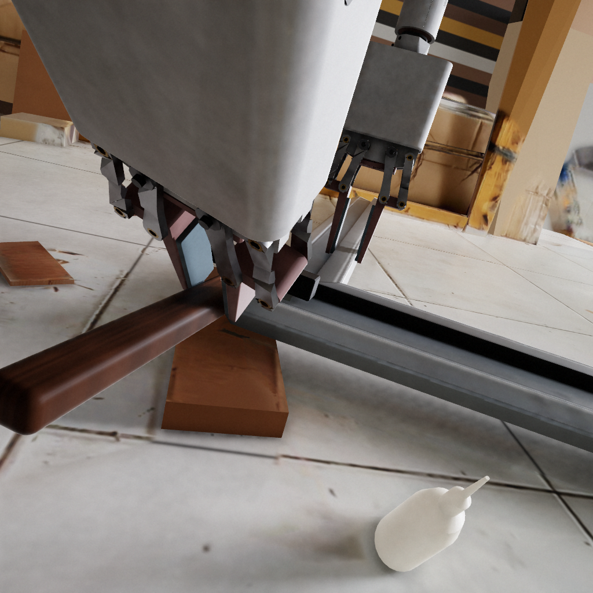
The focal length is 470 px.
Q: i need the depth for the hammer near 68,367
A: 152 mm.
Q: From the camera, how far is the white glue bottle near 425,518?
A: 198 mm.
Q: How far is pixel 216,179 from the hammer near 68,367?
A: 79 mm.
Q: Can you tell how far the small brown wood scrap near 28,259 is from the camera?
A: 394 mm.
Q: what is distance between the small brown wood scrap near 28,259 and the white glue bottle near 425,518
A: 361 mm.
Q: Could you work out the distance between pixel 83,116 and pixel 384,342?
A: 237 mm.
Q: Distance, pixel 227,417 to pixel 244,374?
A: 36 mm.
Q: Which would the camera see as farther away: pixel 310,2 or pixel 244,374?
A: Pixel 244,374.
